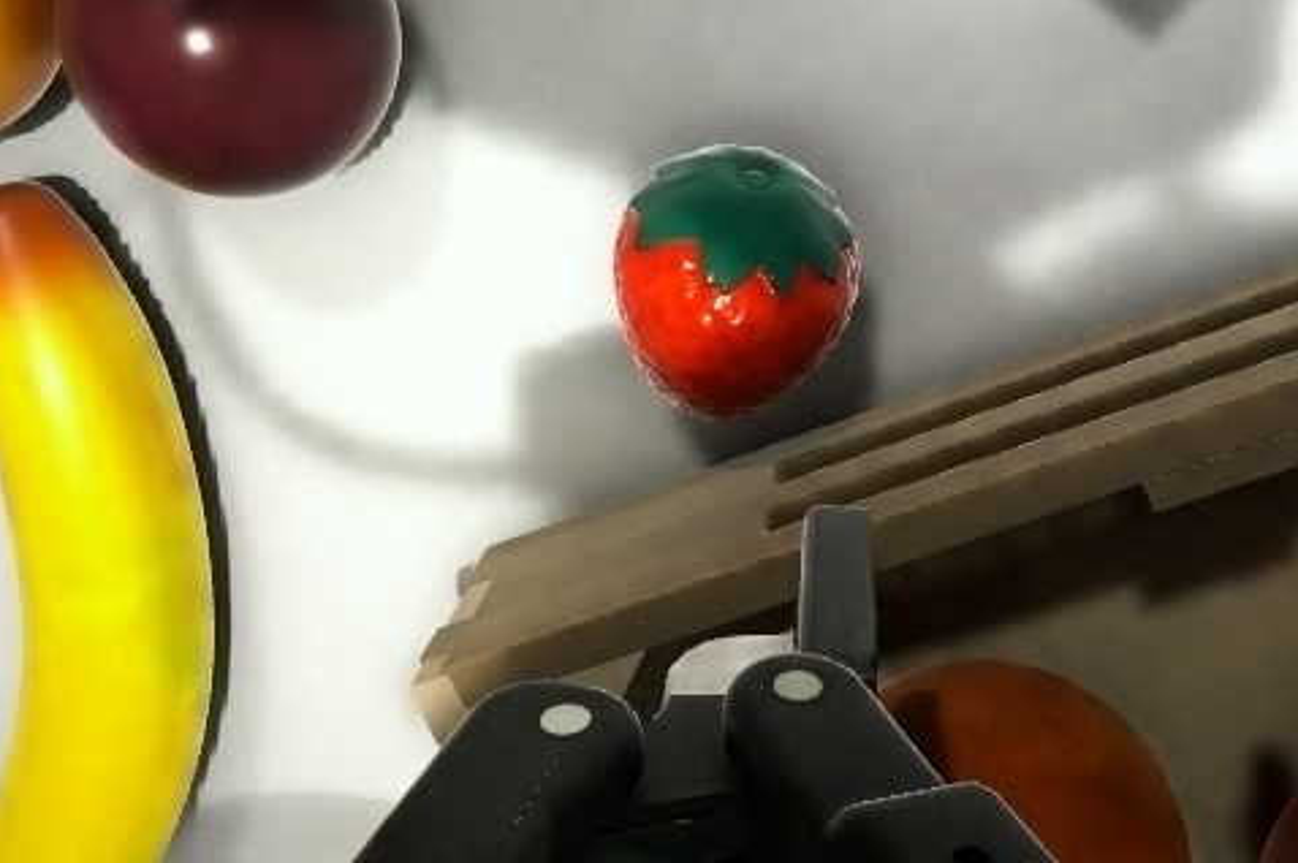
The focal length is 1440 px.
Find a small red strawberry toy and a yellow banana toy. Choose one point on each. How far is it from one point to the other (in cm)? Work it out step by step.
Small red strawberry toy: pixel (720, 280), depth ~ 23.0 cm
Yellow banana toy: pixel (134, 489), depth ~ 26.6 cm
Difference across the image ~ 11.6 cm
Depth difference = 26.6 - 23.0 = 3.6 cm
Distance = sqrt(difference across the image**2 + depth difference**2) = sqrt(11.6**2 + 3.6**2) = 12.1 cm
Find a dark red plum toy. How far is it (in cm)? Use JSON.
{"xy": [161, 9], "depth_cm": 21.8}
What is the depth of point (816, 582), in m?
0.142
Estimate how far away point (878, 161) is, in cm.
26.7
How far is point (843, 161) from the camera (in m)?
0.268
